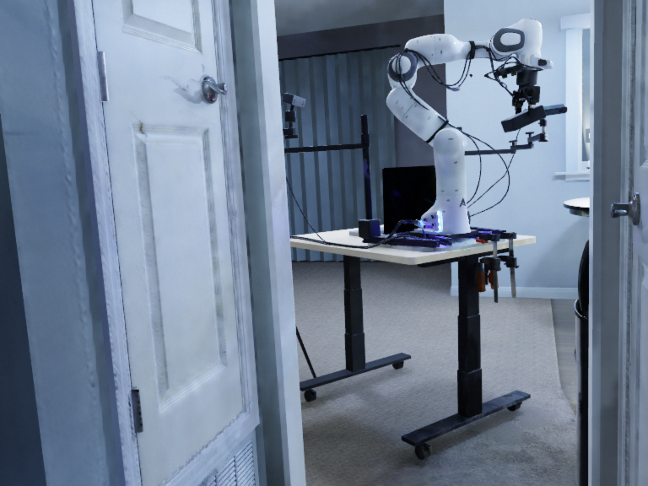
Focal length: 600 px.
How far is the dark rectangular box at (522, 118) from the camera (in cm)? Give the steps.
Physical size ≈ 15.9 cm
Edges: (503, 128), (544, 109)
Size in the image = √((544 − 503)² + (128 − 109)²) = 45 px
Distance from the camera = focal length × physical size ÷ size in the image = 600 × 15.9 ÷ 45 = 212.0 cm
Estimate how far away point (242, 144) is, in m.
1.660
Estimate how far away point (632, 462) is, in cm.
131.1
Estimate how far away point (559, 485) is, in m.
1.943
